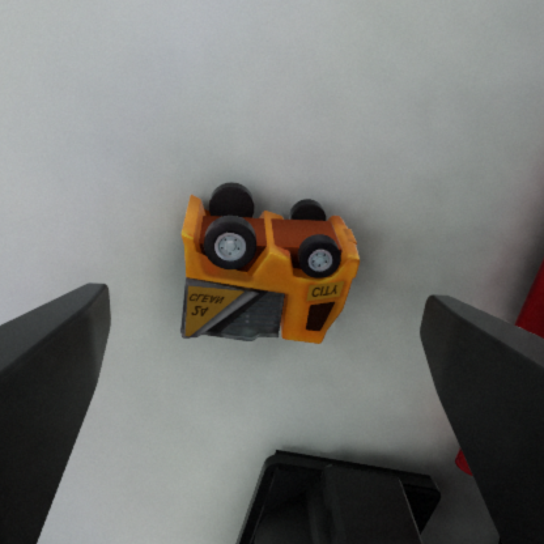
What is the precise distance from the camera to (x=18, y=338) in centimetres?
7.6

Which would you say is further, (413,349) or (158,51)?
(413,349)

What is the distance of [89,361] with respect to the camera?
95 mm

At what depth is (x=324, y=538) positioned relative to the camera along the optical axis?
0.16m

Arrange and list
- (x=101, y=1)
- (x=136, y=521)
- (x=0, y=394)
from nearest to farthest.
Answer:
(x=0, y=394) → (x=101, y=1) → (x=136, y=521)

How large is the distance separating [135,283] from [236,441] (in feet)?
0.23

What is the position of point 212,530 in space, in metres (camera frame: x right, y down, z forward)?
(-0.023, 0.101, 0.205)

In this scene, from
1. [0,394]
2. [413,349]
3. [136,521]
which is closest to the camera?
[0,394]

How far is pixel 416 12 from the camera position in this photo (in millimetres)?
128

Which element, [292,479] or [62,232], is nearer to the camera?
[62,232]

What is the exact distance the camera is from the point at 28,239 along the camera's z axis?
0.483ft

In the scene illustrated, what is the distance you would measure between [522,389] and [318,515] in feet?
0.35

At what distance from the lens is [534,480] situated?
0.08 m

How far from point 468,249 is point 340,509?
8.8 centimetres

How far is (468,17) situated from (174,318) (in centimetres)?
11.4

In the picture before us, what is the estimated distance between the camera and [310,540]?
166mm

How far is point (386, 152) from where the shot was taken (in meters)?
0.14

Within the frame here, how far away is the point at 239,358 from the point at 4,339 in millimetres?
100

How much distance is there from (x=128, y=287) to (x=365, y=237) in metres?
0.07

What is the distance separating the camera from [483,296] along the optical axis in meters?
0.17

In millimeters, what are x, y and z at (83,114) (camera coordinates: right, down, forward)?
(-49, -41, 133)

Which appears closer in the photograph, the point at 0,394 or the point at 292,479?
the point at 0,394

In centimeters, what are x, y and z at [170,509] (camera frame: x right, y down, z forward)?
(-3.9, 9.1, 19.8)
